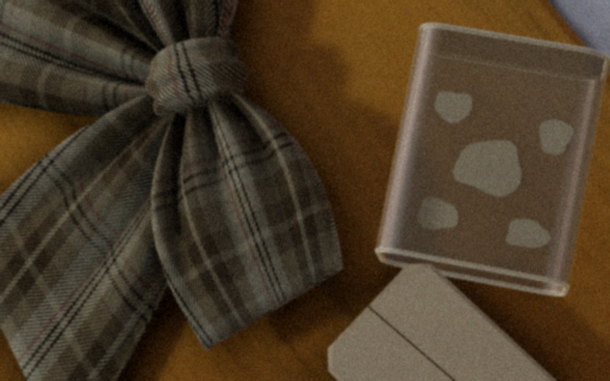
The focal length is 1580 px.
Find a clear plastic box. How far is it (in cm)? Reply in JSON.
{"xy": [508, 194], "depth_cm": 37.8}
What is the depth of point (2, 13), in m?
0.426
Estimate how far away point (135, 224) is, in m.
0.408
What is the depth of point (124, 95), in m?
0.410
